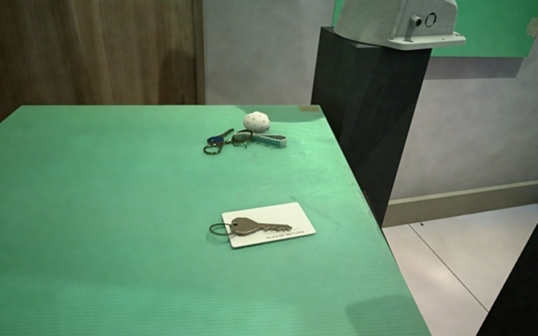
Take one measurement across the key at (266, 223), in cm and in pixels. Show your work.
True size ≈ 10.2 cm
Edges: (211, 233), (307, 217)
Apparent size = √((307 - 211)² + (233 - 217)²) = 97 px
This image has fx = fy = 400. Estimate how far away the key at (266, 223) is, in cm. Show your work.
Distance from the camera = focal length · true size / apparent size = 400 · 10.2 / 97 = 42.1 cm
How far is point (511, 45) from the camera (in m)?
1.140
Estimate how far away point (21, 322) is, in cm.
29.8
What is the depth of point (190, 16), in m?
1.022
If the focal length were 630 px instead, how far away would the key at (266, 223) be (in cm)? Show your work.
Distance from the camera = focal length · true size / apparent size = 630 · 10.2 / 97 = 66.2 cm
